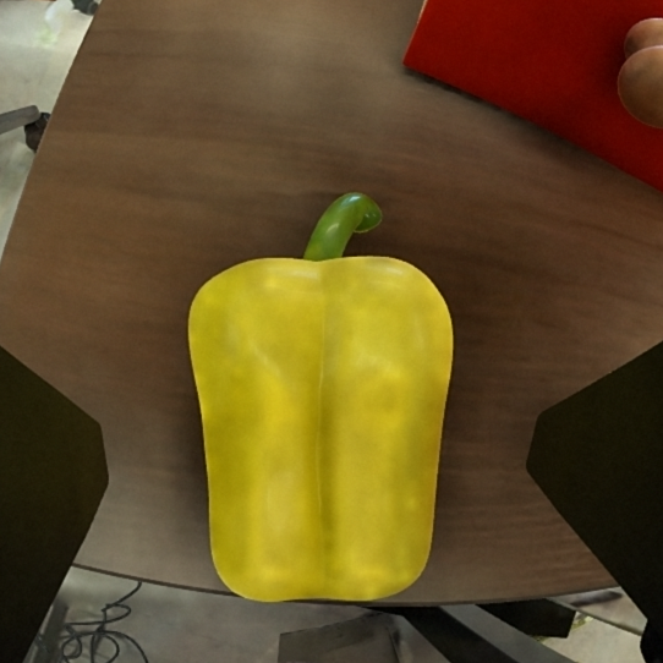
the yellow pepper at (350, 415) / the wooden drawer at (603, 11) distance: 10.9 centimetres
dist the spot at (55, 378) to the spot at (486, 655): 49.2 centimetres
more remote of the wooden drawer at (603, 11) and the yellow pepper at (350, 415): the wooden drawer
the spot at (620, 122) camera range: 12.7 centimetres
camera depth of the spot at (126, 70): 12.8 centimetres
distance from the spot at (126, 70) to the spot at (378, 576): 14.3 centimetres
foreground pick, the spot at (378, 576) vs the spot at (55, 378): the spot at (378, 576)
